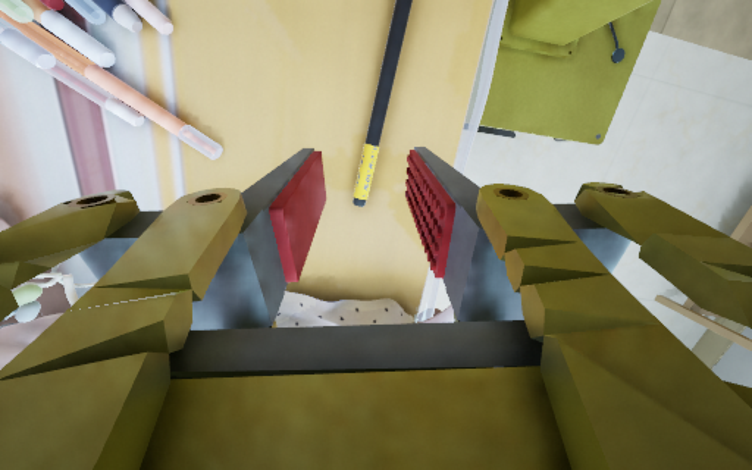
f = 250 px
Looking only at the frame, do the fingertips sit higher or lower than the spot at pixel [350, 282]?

higher

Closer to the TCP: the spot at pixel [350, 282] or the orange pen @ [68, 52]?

the spot at pixel [350, 282]

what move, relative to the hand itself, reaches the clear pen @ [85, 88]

15.6 cm left, 3.2 cm up, 6.4 cm forward

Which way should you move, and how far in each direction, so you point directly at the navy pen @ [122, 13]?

12.4 cm left, 6.5 cm up

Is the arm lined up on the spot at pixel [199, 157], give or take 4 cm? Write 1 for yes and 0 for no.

0

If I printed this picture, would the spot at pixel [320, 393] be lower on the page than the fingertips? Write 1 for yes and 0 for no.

1

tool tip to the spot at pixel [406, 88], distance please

8.7 cm

